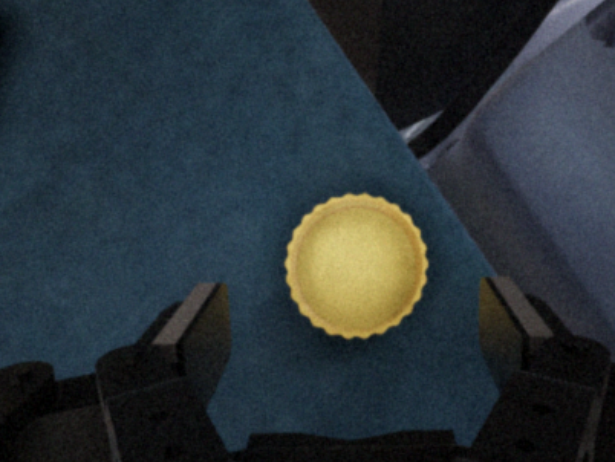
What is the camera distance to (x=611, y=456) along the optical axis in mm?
100

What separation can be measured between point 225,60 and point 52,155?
2.86 inches

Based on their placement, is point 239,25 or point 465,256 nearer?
point 465,256

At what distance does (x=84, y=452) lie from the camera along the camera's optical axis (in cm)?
10.8

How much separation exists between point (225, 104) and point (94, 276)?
77 mm

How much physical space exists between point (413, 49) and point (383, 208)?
0.776 feet

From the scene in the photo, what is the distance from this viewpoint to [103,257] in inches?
8.12

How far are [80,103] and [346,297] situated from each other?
0.124m

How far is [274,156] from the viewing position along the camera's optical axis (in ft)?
0.677

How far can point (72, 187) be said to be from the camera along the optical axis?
21.1cm

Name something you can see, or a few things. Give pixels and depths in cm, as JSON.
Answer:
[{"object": "round yellow container", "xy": [344, 250], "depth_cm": 19.7}]

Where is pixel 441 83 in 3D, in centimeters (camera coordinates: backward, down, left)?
(-48.2, -13.2, -12.0)

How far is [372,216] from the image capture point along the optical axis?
19.8cm

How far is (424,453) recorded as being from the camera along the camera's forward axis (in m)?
0.081

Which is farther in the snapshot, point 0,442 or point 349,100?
point 349,100

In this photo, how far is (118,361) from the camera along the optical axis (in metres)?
0.109

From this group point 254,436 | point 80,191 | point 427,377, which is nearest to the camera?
point 254,436

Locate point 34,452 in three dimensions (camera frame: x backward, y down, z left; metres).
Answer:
(-0.105, 0.038, 0.047)
